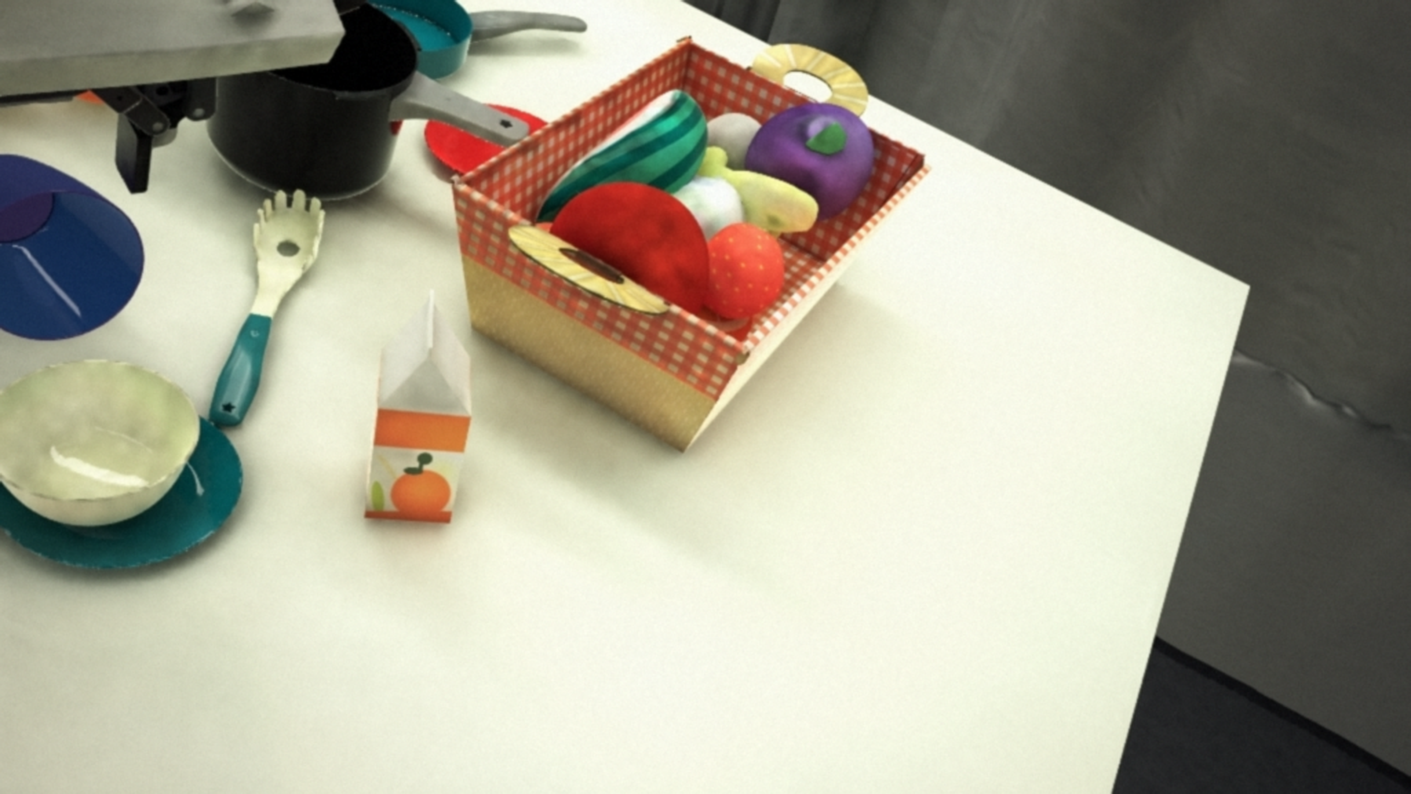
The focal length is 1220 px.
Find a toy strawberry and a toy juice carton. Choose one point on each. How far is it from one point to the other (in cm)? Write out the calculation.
Toy strawberry: pixel (744, 290), depth ≈ 64.6 cm
Toy juice carton: pixel (423, 396), depth ≈ 51.4 cm
Difference across the image ≈ 15.1 cm
Depth difference = 64.6 − 51.4 = 13.2 cm
Straight-line distance = √(difference across the image² + depth difference²) = √(15.1² + 13.2²) = 20.1 cm
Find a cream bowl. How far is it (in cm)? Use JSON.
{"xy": [59, 432], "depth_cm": 53.4}
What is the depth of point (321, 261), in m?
0.686
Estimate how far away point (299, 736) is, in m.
0.475
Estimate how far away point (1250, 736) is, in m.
1.694
